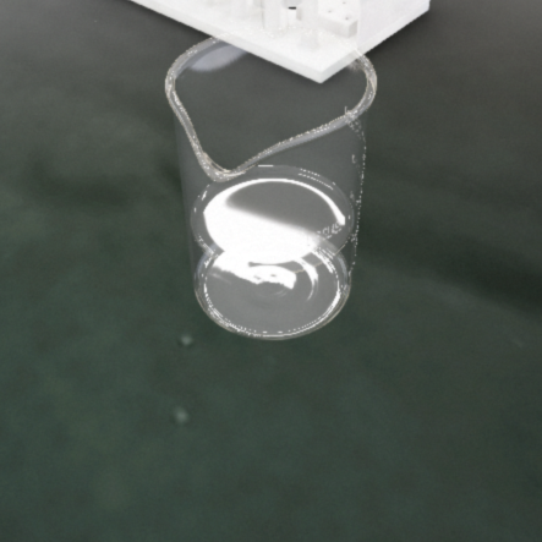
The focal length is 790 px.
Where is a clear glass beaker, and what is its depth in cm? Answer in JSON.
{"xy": [266, 122], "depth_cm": 30.7}
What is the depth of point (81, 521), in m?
0.259
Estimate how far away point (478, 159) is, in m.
0.374
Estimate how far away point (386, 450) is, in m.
0.270
